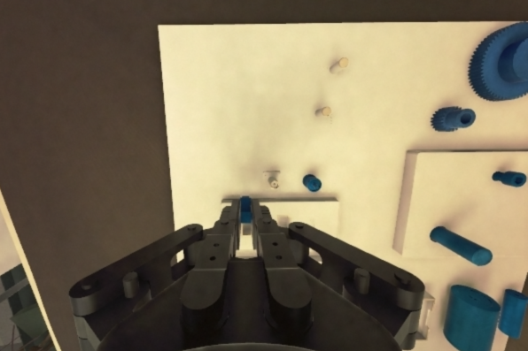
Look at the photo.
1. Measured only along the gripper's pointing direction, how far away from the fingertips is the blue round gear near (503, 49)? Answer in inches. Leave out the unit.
1.3
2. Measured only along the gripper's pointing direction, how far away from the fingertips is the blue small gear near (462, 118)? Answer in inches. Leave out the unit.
1.1
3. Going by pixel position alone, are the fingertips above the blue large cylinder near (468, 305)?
yes
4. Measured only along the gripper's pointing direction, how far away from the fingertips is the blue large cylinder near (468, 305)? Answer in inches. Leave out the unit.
0.7
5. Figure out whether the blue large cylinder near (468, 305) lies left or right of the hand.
right
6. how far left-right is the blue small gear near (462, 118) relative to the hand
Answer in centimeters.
right by 18.9
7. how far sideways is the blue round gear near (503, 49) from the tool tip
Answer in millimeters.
right by 216
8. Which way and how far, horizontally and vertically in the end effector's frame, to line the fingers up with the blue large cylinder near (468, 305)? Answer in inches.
right by 8.7, down by 4.1
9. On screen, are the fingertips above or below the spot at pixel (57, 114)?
below
